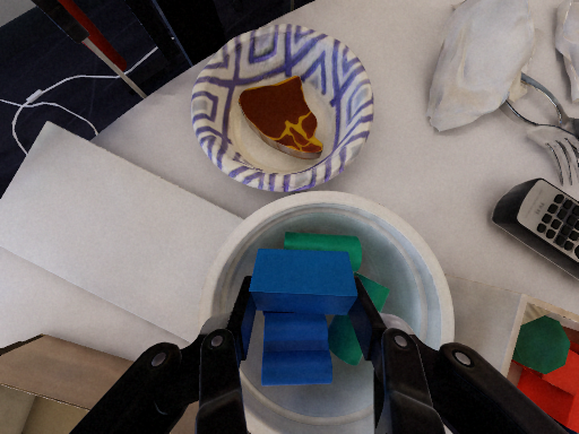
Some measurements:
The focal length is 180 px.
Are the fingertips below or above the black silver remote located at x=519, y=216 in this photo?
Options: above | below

below

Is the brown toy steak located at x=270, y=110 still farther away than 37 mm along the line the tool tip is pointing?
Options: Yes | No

Yes

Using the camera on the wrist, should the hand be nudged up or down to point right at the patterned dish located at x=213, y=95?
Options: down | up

up

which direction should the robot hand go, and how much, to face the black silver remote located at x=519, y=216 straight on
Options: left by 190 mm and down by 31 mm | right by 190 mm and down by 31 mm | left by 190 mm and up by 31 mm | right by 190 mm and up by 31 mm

right by 190 mm and up by 31 mm

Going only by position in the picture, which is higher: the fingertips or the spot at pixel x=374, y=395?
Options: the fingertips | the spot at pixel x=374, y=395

the fingertips

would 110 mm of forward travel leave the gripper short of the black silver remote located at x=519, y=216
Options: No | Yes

No

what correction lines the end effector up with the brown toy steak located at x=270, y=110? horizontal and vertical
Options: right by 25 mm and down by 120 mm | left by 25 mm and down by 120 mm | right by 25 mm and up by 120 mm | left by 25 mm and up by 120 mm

left by 25 mm and up by 120 mm

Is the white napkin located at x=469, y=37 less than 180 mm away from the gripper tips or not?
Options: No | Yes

No

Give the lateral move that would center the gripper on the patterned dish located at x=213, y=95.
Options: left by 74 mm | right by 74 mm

left by 74 mm

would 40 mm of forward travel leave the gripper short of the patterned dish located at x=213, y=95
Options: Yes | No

Yes

